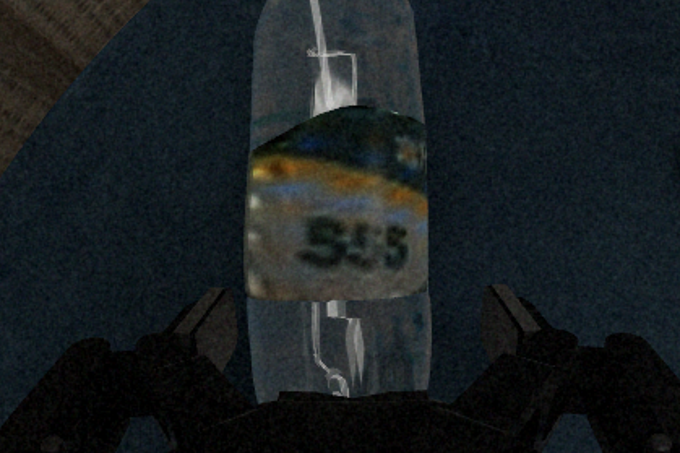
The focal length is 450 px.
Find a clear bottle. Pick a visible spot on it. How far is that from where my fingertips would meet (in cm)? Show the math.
Where the fingertips would meet: at (357, 307), depth ≈ 15.4 cm
Clear bottle: at (349, 299), depth ≈ 12.9 cm
Ahead = object depth − fingertip depth = 12.9 − 15.4 = -2.5 cm
Right of the fingertips ≈ -0.2 cm
Down from the fingertips ≈ -0.8 cm
Straight-line distance = √(ahead² + right² + down²) = √((-2.5)² + (-0.2)² + (-0.8)²) = 2.6 cm
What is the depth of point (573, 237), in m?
0.200
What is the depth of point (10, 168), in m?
0.196
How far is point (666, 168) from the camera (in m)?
0.207
